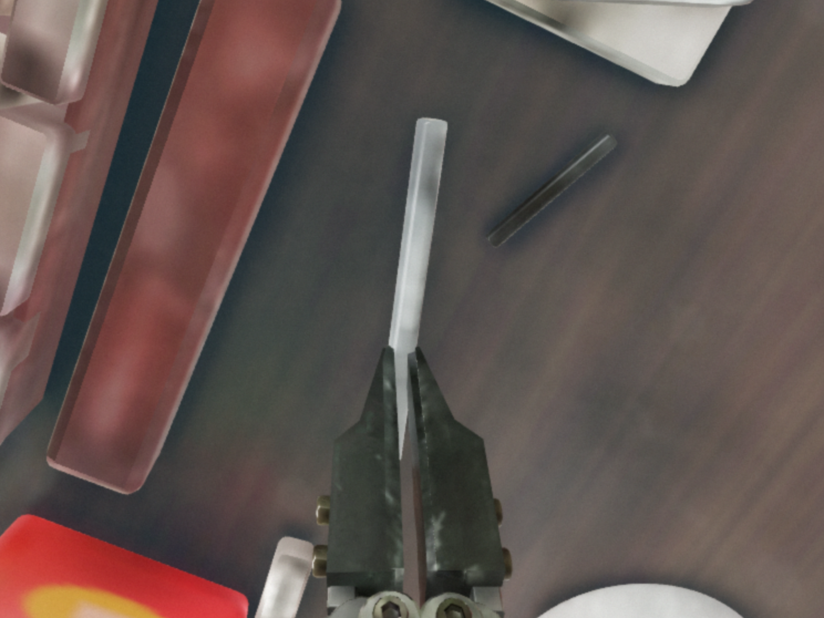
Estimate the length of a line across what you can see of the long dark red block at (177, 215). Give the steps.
Actual size ~ 2.9 cm
Endpoints: (132, 198), (246, 241)
Apparent size = sqrt((246 - 132)**2 + (241 - 198)**2) = 122 px
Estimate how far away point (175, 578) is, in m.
0.215
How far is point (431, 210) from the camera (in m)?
0.141
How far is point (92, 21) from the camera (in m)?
0.132
